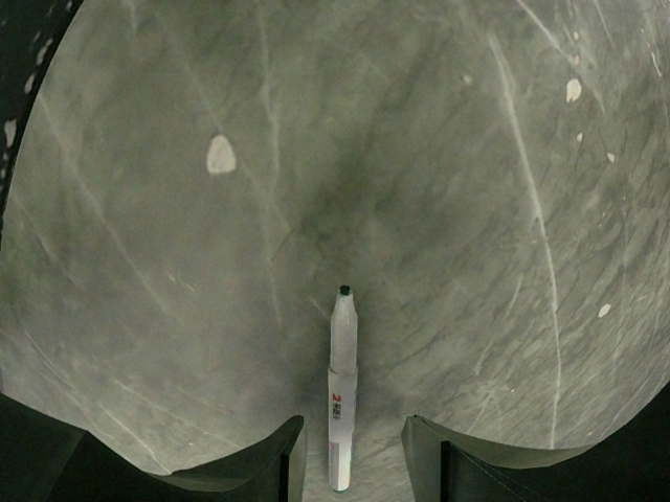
What's the camera's distance to the white pen at pixel [340, 371]?
That's 0.102 m.
Which of these two is further from the camera: the spot at [94, 212], the spot at [231, 17]?
The farther one is the spot at [94, 212].
depth from camera for the spot at [230, 174]
Depth: 0.084 m.
how far between the spot at [94, 212] and the spot at [544, 221]
roughly 0.148 m
How much is the distance from the spot at [230, 174] to the white pen at pixel [340, 371]?
That's roughly 0.070 m.
